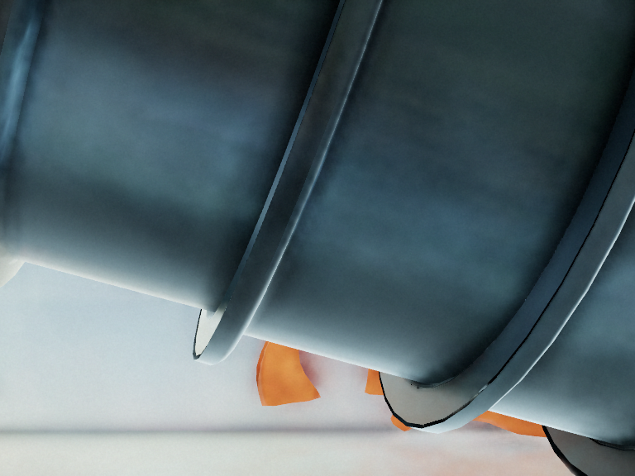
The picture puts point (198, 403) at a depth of 7.4 in.
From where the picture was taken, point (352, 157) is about 3.1 in away.
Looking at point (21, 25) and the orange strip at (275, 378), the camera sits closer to point (21, 25).
